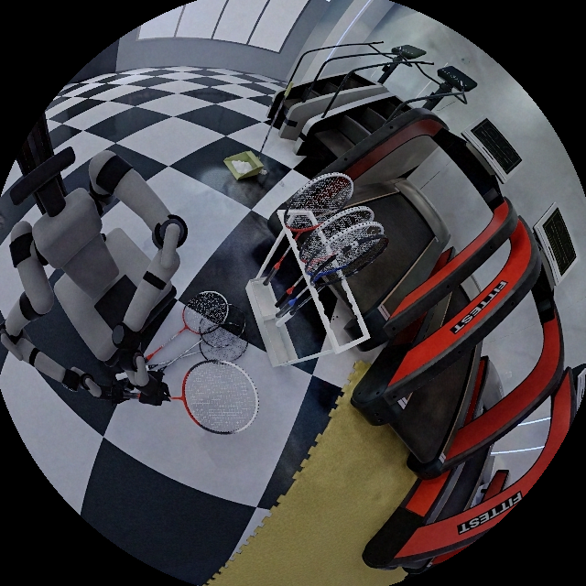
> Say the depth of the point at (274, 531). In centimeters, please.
Around 58.9 centimetres.
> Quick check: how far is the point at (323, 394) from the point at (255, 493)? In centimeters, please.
Around 65.9 centimetres.
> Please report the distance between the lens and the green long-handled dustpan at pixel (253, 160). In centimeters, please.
Around 148.7 centimetres.
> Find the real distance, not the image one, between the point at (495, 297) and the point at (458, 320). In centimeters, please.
Around 23.9 centimetres.
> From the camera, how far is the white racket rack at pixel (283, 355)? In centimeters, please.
Around 106.0 centimetres.
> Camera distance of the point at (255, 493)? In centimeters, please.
Around 69.0 centimetres.
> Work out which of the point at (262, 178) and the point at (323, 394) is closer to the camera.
The point at (323, 394).
